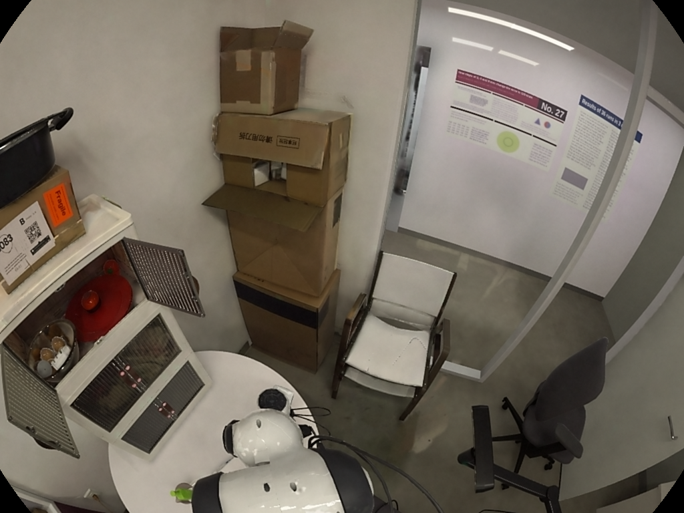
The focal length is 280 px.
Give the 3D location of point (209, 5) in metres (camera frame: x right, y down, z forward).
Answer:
(-0.524, -0.991, 0.686)

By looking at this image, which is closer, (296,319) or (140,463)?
(140,463)

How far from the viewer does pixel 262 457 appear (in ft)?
0.88

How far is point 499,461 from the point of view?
1.33 meters

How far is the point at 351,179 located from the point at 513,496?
2290 mm

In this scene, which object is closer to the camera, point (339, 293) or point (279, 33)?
point (279, 33)

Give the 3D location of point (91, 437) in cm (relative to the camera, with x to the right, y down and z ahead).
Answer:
(-108.5, 78.4, 66.3)

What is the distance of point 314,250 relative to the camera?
4.093 feet

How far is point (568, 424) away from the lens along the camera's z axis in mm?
1050

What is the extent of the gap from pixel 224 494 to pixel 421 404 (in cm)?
185.2

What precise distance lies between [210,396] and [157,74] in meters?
1.25

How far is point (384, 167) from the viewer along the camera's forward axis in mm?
1255

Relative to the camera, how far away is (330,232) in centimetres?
133.0

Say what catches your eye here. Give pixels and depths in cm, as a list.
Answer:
- office chair (559, 416): 110.3 cm
- big carton (283, 318): 155.8 cm
- open carton (296, 135): 93.3 cm
- white storage cabinet (115, 416): 53.3 cm

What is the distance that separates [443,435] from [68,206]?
216.3 centimetres

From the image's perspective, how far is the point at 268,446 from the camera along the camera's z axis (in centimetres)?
28.1

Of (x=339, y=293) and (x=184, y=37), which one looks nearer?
(x=184, y=37)

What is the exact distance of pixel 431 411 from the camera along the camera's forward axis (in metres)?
1.68
